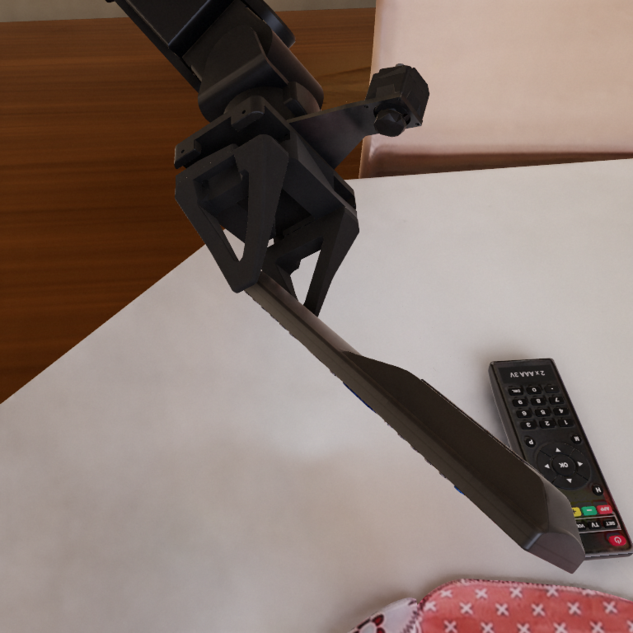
Operator: Is pixel (219, 161) nearer the camera than the long black remote at (432, 434) is?
Robot: no
Operator: Which sits closer to the camera, pixel (518, 382) or pixel (319, 194), in this frame?
Robot: pixel (319, 194)
Operator: How much deeper does pixel (97, 124) sit in the image than pixel (116, 222)? (in m) Just the number.
Robot: 0.300
Operator: Estimate the true distance between pixel (161, 123) and the long black remote at (432, 434). (in m) Just the number.
Robot: 2.019
Operator: Kindly provide the distance between pixel (97, 124) and pixel (116, 222). (in m) Just the number.
Robot: 0.471
Operator: From this vantage point, how far off is pixel (161, 123)? (in m) Just the number.
Robot: 2.101
Operator: Where along the depth axis is pixel (39, 311), counting from the camera? (in m) Just the number.
Robot: 1.562
Operator: What's the straight distance from pixel (39, 311) over to pixel (219, 161)? (in m) Just the number.
Robot: 1.324
